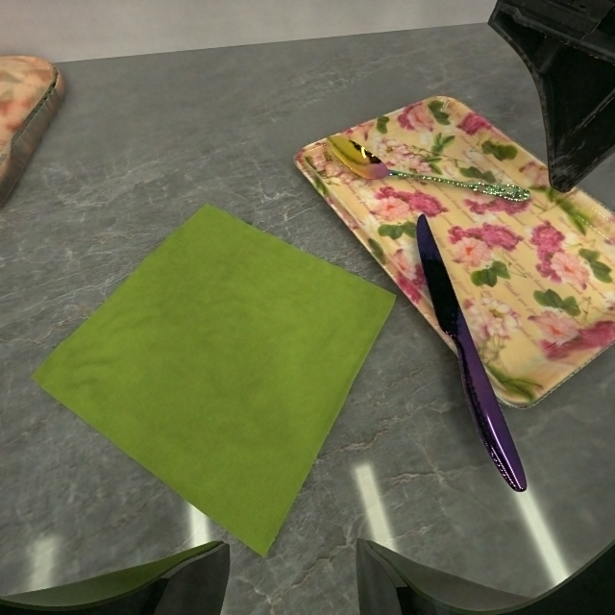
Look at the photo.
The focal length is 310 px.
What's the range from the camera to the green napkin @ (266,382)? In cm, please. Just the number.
22
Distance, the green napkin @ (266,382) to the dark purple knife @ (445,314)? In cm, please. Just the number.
14
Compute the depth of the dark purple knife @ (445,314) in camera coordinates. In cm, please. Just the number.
23
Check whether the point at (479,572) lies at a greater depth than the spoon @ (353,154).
no
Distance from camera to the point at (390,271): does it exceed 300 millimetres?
no
